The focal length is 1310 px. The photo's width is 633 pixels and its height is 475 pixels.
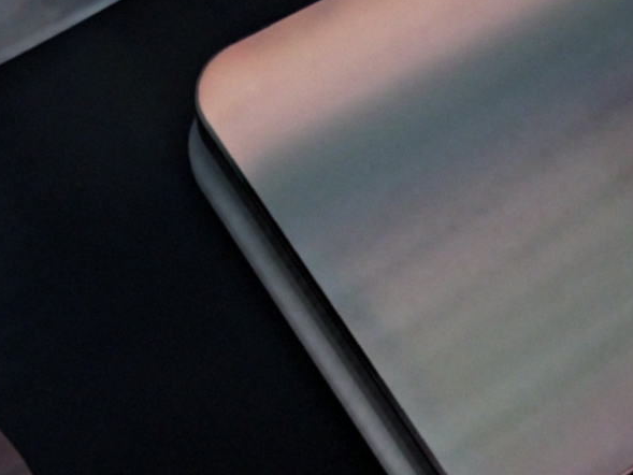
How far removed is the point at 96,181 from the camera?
309 mm

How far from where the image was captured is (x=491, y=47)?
0.936 ft

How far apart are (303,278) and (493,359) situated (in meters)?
0.041

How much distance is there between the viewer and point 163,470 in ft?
0.903

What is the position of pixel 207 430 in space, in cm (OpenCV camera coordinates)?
(-2.3, 4.1, 27.9)

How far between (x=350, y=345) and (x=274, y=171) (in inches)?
1.63

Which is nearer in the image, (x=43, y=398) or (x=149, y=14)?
(x=43, y=398)

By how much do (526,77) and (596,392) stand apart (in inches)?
2.83

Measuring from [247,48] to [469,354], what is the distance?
8.5 centimetres

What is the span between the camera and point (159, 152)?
0.312 metres

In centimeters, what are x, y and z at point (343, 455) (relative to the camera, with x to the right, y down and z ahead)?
(0.6, 4.6, 27.6)

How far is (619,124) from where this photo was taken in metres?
0.276

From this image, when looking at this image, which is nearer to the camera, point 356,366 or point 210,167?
point 356,366

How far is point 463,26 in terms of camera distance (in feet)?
0.946

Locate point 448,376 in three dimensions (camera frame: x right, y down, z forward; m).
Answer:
(0.025, 0.026, 0.250)

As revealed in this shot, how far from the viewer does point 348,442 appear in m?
0.277

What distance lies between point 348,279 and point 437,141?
0.037 metres

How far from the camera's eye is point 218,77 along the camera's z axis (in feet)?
0.930

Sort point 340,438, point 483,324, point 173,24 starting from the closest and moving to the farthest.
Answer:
point 483,324, point 340,438, point 173,24

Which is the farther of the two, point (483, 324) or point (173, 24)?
point (173, 24)

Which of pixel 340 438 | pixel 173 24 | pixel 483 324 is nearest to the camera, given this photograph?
pixel 483 324

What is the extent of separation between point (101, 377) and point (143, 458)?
21mm

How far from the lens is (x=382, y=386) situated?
9.84 inches
